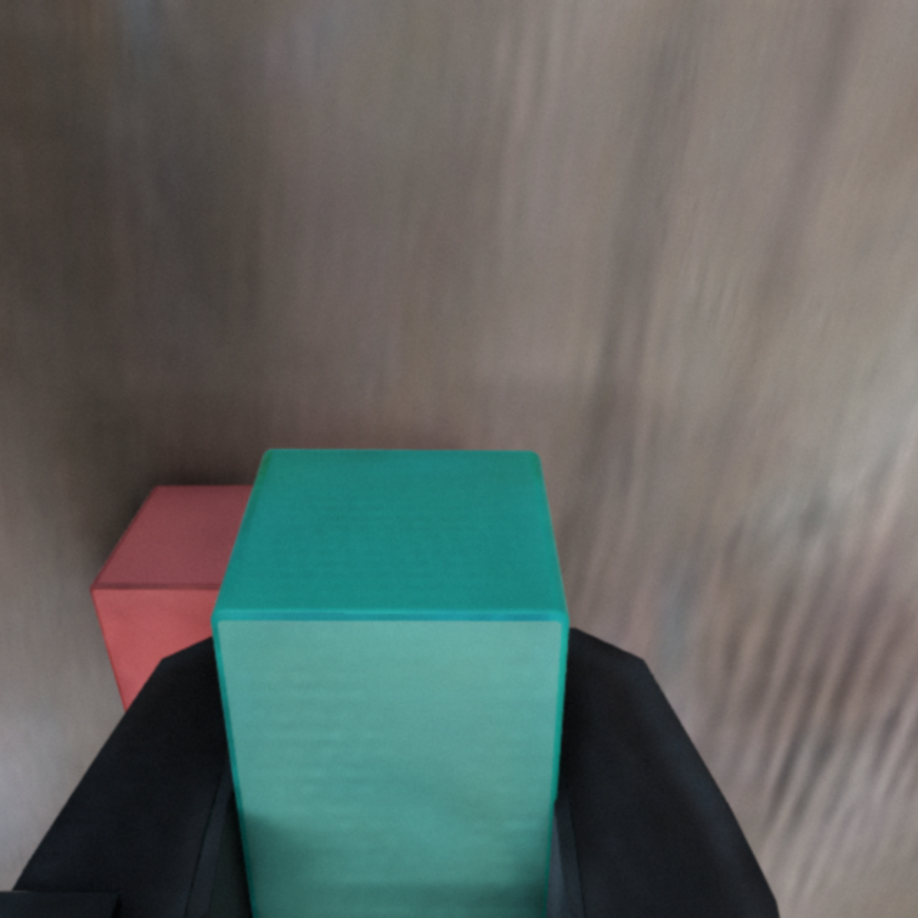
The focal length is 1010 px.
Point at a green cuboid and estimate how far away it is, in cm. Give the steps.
Pixel: (380, 702)
Endpoints: (219, 683), (564, 683)
Span in pixels = 564 - 219 = 345 px
Physical span ≈ 2.9 cm
Depth = focal length · physical span / span in pixels = 1010 · 2.9 / 345 = 8.5 cm
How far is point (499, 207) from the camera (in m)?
0.146
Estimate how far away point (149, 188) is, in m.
0.149
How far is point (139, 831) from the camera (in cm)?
8.8
